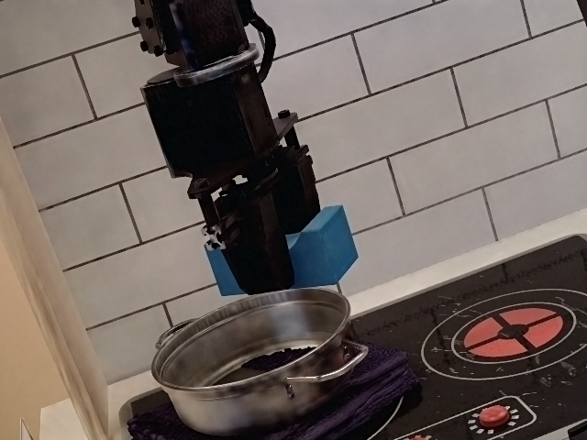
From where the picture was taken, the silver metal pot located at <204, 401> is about 21 in away.
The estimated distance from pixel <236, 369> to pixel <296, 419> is 3 in.
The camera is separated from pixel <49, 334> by 23 in.
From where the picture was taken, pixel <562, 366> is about 21 in away.
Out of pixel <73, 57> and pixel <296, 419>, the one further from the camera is pixel <73, 57>.
